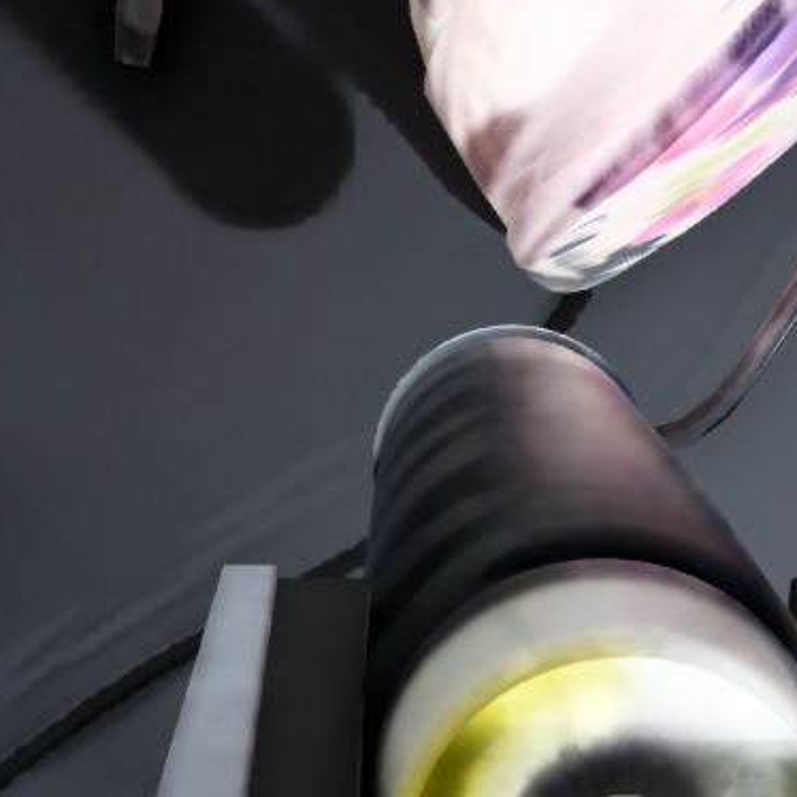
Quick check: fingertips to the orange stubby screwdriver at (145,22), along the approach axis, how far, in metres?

0.197 metres from the fingertips.

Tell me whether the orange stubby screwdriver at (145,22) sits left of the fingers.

yep

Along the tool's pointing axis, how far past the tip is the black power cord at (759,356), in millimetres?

Still 128 millimetres.

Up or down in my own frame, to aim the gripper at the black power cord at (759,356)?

Go down.

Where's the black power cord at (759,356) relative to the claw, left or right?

Confirmed: right.

